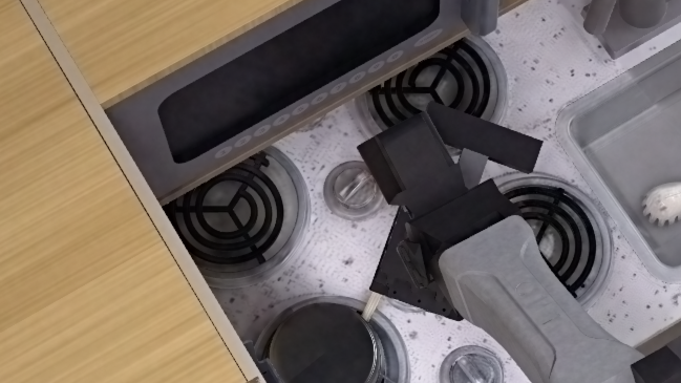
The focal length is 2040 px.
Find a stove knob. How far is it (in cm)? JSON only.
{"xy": [358, 192], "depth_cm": 173.5}
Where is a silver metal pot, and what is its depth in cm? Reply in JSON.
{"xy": [336, 368], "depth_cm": 164.4}
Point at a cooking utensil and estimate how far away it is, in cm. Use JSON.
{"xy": [664, 196], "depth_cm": 178.7}
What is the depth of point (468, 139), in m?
1.53
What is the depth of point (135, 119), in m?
1.34
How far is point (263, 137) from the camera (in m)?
1.50
